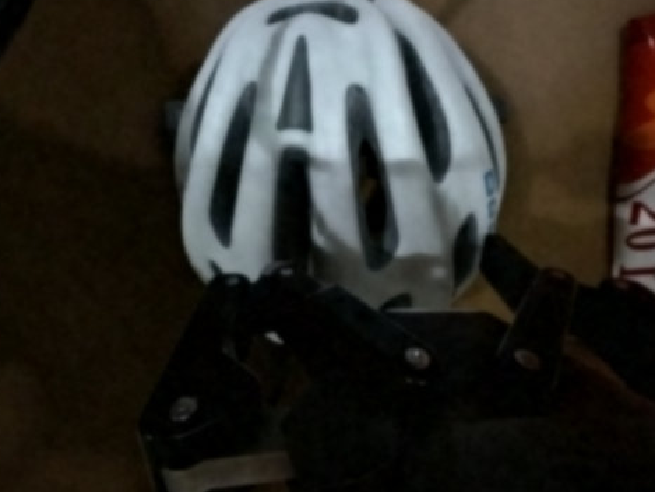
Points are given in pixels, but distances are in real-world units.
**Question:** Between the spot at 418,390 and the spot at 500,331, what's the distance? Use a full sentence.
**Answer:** The spot at 500,331 lies at a distance from the spot at 418,390 of about 3.7 centimeters.

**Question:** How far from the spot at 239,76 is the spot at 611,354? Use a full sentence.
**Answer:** The straight-line distance between the spot at 611,354 and the spot at 239,76 is 17.8 centimeters.

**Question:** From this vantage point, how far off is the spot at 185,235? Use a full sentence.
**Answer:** Along the camera's viewing axis, the spot at 185,235 is 17.8 centimeters out.

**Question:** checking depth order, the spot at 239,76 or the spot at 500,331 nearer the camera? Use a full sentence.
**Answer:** Between the spot at 239,76 and the spot at 500,331, the one that comes first in depth is the spot at 500,331.

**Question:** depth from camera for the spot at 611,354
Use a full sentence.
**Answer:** From the viewpoint of this photo, the spot at 611,354 is 11.0 centimeters away.

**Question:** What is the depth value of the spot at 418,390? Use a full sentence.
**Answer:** The estimated depth of the spot at 418,390 from the camera is 6.9 centimeters.

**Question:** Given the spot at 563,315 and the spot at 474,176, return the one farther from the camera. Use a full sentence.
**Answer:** Of the spot at 563,315 and the spot at 474,176, the one sitting further away is the spot at 474,176.

